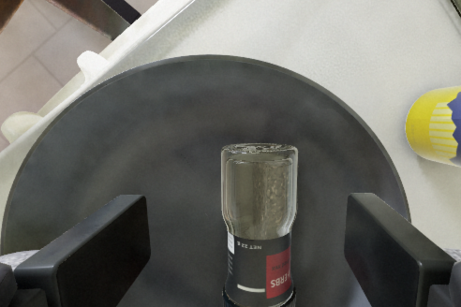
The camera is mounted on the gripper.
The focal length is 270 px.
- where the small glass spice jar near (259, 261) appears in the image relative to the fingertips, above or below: below
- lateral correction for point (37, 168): left
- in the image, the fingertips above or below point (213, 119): below
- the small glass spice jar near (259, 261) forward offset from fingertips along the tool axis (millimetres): 47
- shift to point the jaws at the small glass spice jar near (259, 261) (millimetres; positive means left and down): (-3, 46)
